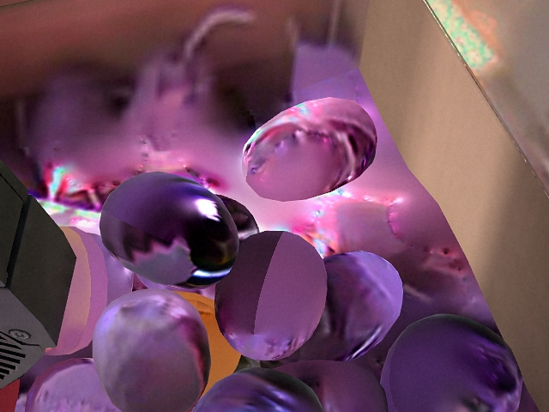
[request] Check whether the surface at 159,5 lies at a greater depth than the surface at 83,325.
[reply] yes
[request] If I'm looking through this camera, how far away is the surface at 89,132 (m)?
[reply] 0.589
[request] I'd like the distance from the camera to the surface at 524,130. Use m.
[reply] 0.501
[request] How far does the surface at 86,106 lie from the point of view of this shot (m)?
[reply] 0.579
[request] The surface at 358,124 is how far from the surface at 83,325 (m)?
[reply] 0.137
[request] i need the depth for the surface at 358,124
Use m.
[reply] 0.561
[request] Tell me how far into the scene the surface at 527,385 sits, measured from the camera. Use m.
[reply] 0.519
